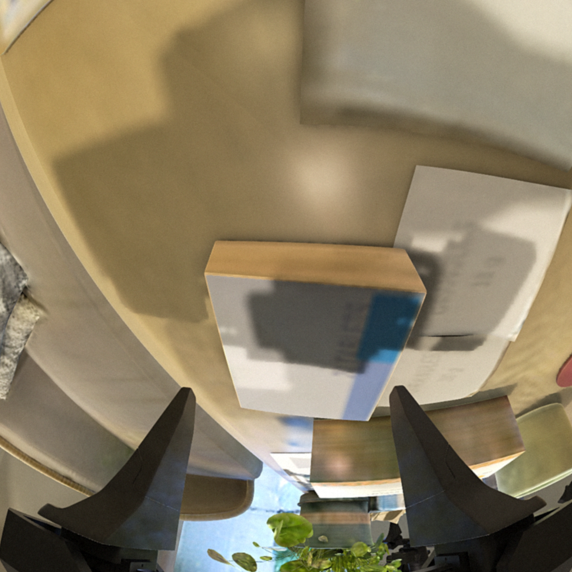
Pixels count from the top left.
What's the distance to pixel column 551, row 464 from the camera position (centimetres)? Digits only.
14.4
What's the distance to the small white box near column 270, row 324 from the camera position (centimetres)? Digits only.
10.7
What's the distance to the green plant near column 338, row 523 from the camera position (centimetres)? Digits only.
35.2
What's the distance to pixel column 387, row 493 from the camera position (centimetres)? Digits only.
19.4
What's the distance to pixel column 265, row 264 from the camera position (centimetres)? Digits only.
9.7
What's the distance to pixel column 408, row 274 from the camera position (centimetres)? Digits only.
9.2
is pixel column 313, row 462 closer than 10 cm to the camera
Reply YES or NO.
NO.
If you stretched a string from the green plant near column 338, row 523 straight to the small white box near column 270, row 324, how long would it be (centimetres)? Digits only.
45.2
